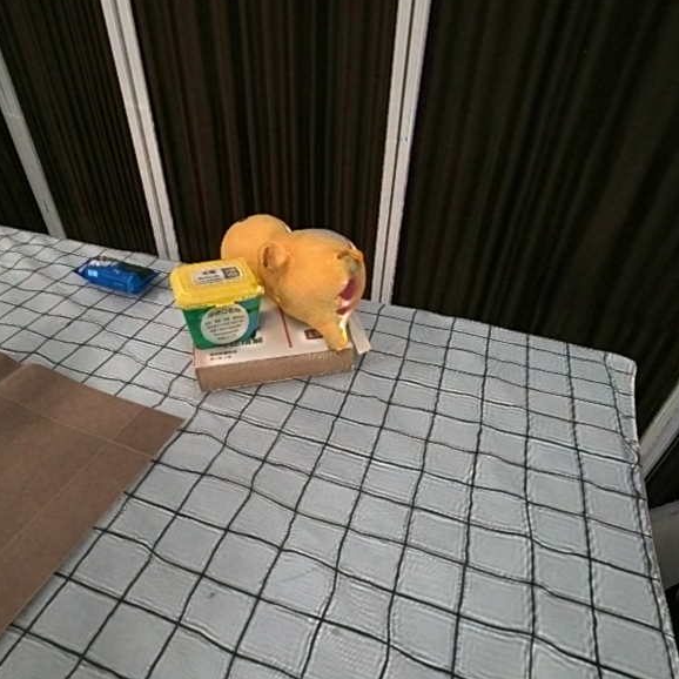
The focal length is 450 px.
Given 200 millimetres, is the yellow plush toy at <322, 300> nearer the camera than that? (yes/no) no
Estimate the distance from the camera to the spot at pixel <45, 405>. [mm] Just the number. 463
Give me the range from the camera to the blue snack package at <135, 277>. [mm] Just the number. 626
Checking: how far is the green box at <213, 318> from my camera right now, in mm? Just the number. 466
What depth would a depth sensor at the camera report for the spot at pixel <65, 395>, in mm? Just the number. 477
